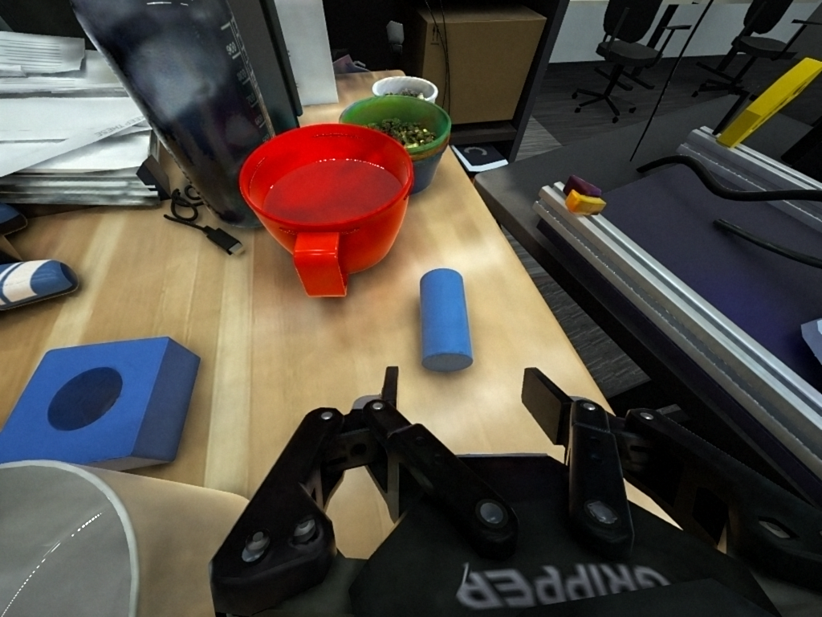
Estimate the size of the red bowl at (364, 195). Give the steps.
Physical size ~ 13.7 cm
Edge pixels: (275, 238), (406, 152)
Size in the image = sqrt((406 - 275)**2 + (238 - 152)**2) = 157 px
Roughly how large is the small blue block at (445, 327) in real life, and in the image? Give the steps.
Physical size ~ 8.3 cm
Edge pixels: (444, 268), (447, 371)
Size in the image = sqrt((447 - 444)**2 + (371 - 268)**2) = 103 px
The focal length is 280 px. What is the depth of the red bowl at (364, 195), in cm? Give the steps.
Depth = focal length * physical size / size in the image = 280 * 13.7 / 157 = 24.4 cm
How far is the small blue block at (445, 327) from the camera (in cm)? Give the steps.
Depth = focal length * physical size / size in the image = 280 * 8.3 / 103 = 22.6 cm
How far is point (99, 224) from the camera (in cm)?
30.3
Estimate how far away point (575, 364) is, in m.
0.234
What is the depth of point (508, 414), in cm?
21.1
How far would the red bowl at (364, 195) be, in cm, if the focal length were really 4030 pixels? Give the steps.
Depth = focal length * physical size / size in the image = 4030 * 13.7 / 157 = 351.7 cm
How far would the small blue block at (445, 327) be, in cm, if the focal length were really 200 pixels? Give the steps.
Depth = focal length * physical size / size in the image = 200 * 8.3 / 103 = 16.1 cm
